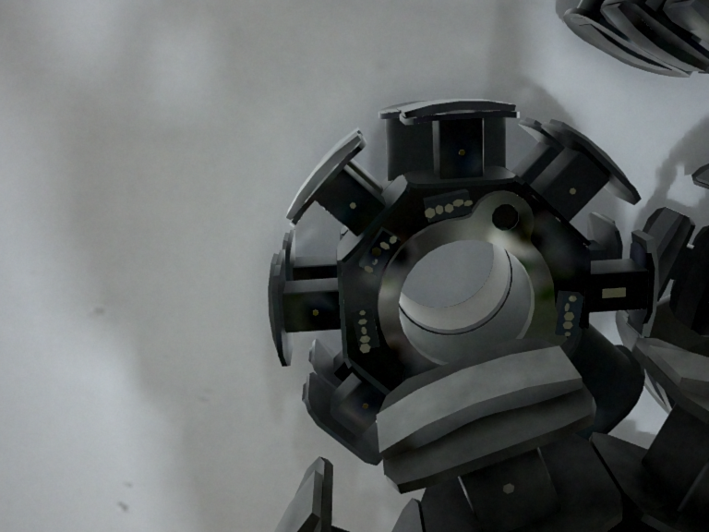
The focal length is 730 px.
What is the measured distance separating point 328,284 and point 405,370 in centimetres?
2.5

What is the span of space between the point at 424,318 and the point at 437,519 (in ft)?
0.349

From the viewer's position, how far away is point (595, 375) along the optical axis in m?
0.157

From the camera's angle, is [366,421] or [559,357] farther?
[366,421]

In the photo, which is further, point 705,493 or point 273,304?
point 273,304

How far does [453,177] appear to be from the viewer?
0.151 m

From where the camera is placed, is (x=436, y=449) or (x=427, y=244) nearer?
(x=436, y=449)

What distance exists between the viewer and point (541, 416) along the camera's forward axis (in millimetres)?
74

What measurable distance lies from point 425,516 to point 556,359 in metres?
0.025

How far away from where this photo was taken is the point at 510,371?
0.081 meters

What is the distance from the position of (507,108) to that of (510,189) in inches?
0.65

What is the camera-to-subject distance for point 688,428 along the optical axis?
0.272ft

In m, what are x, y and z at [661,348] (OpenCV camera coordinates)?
(0.035, 0.010, 0.084)

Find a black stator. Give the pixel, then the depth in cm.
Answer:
[538,252], 15.3 cm

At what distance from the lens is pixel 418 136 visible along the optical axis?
0.549 feet

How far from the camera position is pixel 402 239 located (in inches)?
6.07

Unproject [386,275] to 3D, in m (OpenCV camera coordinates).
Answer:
(0.007, 0.002, 0.154)

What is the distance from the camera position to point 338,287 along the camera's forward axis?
15.2 cm
